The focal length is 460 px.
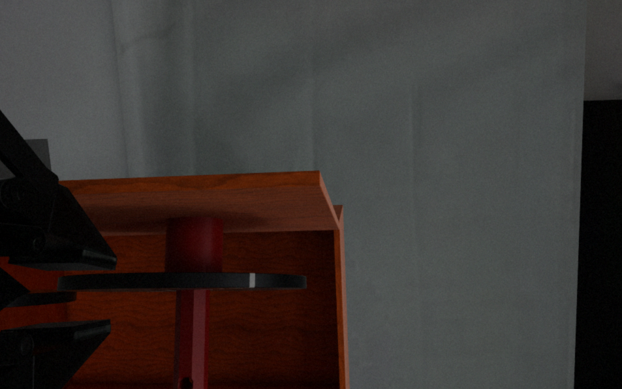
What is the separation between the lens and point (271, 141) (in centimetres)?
108.6

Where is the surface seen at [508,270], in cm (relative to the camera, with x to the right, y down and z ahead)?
(46.3, 17.8, 108.1)

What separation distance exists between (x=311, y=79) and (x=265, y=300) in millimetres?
674

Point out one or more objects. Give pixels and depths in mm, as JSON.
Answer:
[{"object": "disc", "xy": [152, 284], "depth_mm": 208}]

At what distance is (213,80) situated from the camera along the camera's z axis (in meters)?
1.077

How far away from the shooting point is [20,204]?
115 mm

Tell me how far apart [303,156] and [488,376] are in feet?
2.288

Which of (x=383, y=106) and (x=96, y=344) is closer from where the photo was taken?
(x=96, y=344)

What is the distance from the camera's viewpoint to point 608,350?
1157 millimetres

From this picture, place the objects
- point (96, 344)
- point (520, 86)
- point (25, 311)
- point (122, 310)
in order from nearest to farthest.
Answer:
1. point (96, 344)
2. point (25, 311)
3. point (122, 310)
4. point (520, 86)

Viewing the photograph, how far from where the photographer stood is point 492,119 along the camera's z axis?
1036 millimetres

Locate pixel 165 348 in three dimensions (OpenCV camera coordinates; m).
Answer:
(-0.163, 0.172, 0.517)

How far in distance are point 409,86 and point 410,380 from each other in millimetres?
712

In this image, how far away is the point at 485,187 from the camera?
1.056m

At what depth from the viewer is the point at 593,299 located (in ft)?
3.748

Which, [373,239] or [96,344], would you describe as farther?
[373,239]

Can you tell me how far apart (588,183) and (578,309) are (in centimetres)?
31.6

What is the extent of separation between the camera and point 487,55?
101.7cm
